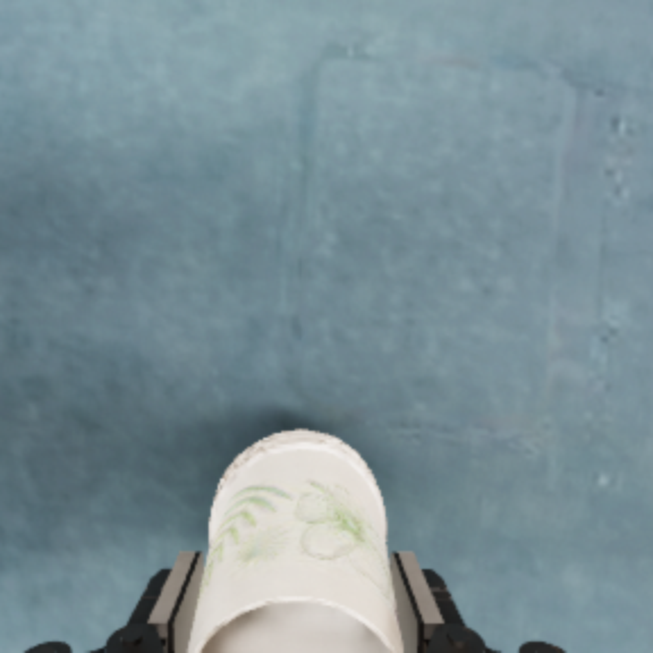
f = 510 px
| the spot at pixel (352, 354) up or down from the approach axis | up |
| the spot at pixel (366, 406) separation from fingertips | 9.5 centimeters |
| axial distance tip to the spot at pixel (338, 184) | 8.2 centimeters |
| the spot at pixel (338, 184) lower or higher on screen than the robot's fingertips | higher |
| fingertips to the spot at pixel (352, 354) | 10.5 centimeters |
